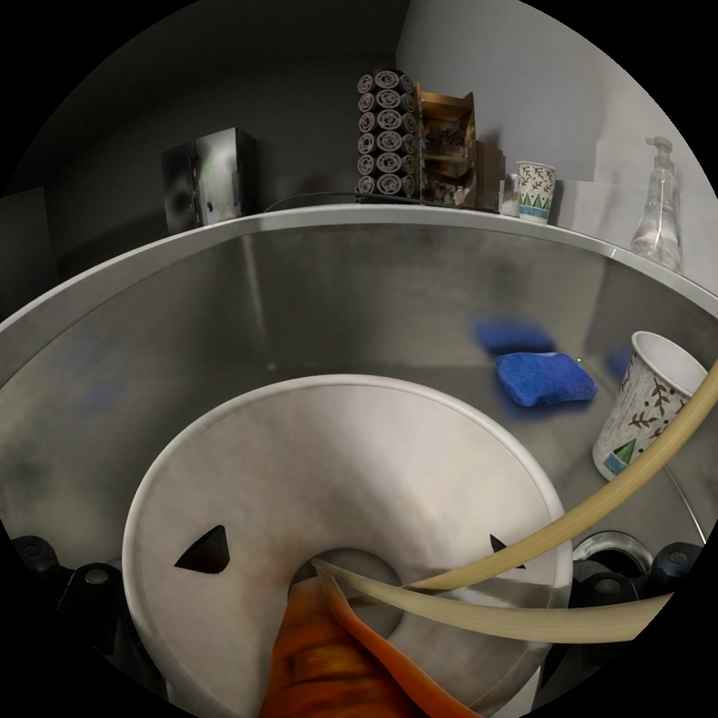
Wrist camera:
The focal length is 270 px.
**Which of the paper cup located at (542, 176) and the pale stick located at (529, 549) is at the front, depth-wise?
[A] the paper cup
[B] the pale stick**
B

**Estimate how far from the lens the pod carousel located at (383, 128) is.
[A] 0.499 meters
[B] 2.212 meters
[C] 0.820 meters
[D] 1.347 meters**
A

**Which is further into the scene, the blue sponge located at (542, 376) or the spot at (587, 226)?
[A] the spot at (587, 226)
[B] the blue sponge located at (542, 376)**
A

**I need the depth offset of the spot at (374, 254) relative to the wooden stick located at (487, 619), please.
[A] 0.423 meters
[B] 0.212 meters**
B

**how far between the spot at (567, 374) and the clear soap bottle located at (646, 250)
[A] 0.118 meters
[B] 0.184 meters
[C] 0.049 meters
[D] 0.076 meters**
B

